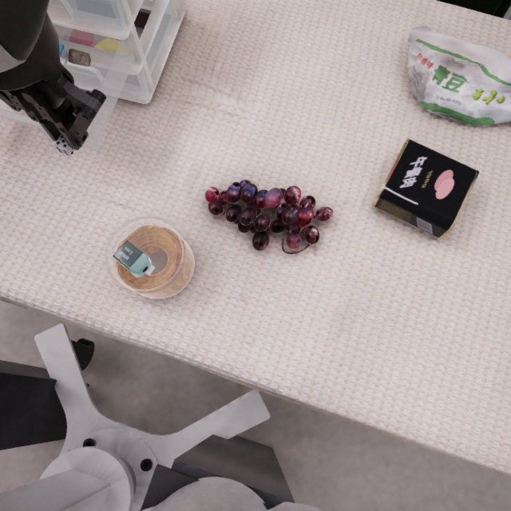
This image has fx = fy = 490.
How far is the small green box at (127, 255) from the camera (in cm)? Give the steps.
Real span ≈ 2.4 cm
Edge pixels: (121, 264), (135, 246)
Apparent span = √((135 - 121)² + (264 - 246)²) = 23 px
Depth = focal length × real span / apparent span = 490 × 2.4 / 23 = 51.1 cm
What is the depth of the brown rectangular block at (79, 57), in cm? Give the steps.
Real span ≈ 2.8 cm
Edge pixels: (68, 55), (90, 60)
Apparent span = √((90 - 68)² + (60 - 55)²) = 23 px
Depth = focal length × real span / apparent span = 490 × 2.8 / 23 = 59.7 cm
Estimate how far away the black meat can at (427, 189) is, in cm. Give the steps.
Real span ≈ 9.5 cm
Edge pixels: (389, 171), (463, 207)
Apparent span = √((463 - 389)² + (207 - 171)²) = 82 px
Depth = focal length × real span / apparent span = 490 × 9.5 / 82 = 56.8 cm
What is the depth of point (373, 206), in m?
0.62
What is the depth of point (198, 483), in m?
0.53
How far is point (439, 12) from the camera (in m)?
0.72
